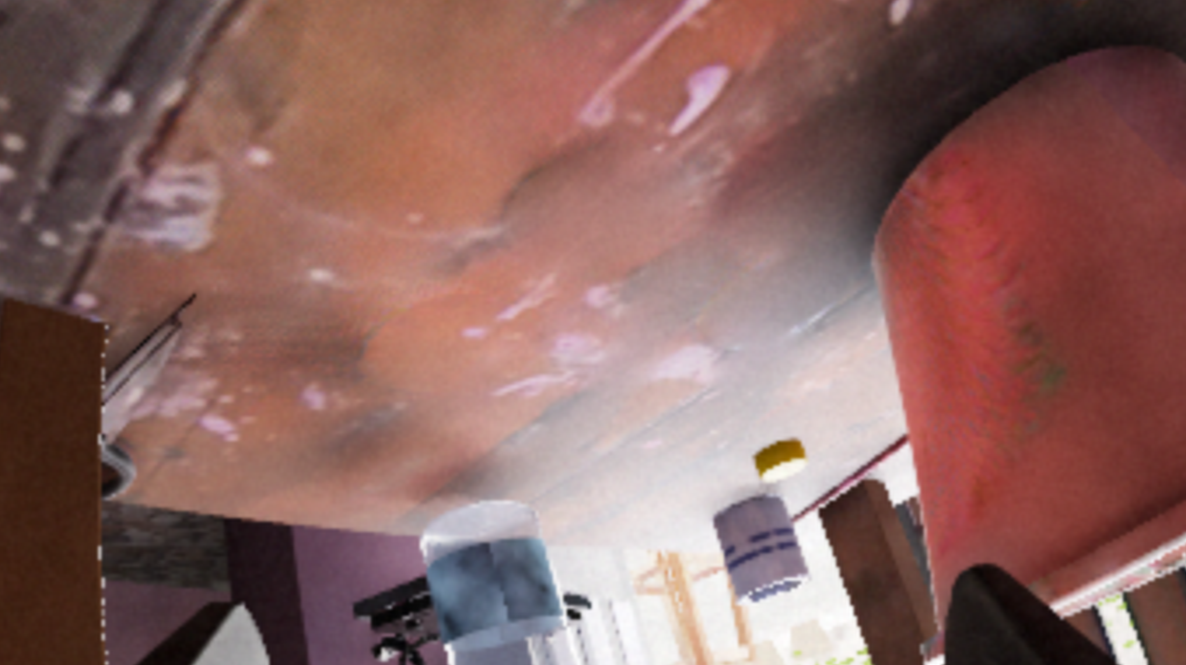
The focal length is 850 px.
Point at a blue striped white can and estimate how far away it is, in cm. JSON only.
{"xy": [764, 551], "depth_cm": 55.0}
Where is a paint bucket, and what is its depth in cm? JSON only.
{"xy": [1156, 330], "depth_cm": 18.8}
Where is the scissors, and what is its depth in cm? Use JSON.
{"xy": [155, 351], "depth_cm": 26.0}
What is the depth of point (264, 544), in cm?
185.9
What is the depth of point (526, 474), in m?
0.435
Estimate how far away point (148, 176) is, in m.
0.203
